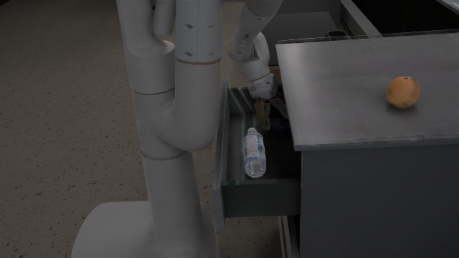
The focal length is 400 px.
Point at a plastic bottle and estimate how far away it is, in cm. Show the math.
Position in the image: (256, 156)
Opposite edges: (243, 154), (265, 153)
Size in the image = sqrt((265 - 243)**2 + (154 - 153)**2) = 22 px
Real size ~ 6.3 cm
Distance = focal length * real size / size in the image = 400 * 6.3 / 22 = 114.5 cm
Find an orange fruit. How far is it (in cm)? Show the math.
Position in the image: (404, 94)
Opposite edges: (403, 76), (403, 108)
Size in the image = 108 - 76 = 32 px
Real size ~ 7.2 cm
Distance = focal length * real size / size in the image = 400 * 7.2 / 32 = 90.0 cm
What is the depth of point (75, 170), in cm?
230.8
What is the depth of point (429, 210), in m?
0.947
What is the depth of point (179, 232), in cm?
134.7
